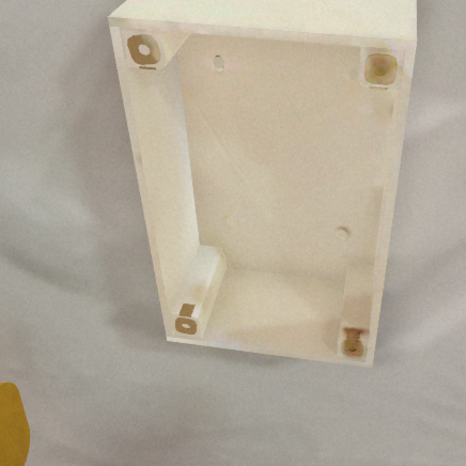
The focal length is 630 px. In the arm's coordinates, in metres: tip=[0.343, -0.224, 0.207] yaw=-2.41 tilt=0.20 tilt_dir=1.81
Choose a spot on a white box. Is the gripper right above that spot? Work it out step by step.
White box: pixel (244, 152)
Where the gripper would land: (376, 81)
Error right in the picture ~ -0.040 m
Error up in the picture ~ -0.026 m
Picture right, in the arm's axes = (cos(yaw), sin(yaw)) = (cos(-2.41), sin(-2.41)) = (-0.744, -0.668)
Picture up, in the arm's axes = (-sin(yaw), cos(yaw)) = (0.668, -0.744)
Move = error right * picture right + error up * picture up = -0.040 * (-0.744, -0.668) + (-0.026) * (0.668, -0.744) = (0.012, 0.046) m
Target = tip + move = (0.343, -0.224) + (0.012, 0.046) = (0.355, -0.178) m
Length of the move = sqrt(0.012**2 + 0.046**2) = 0.048 m
Lined up (within 0.02 m)? 0.048 >= 0.02, so no
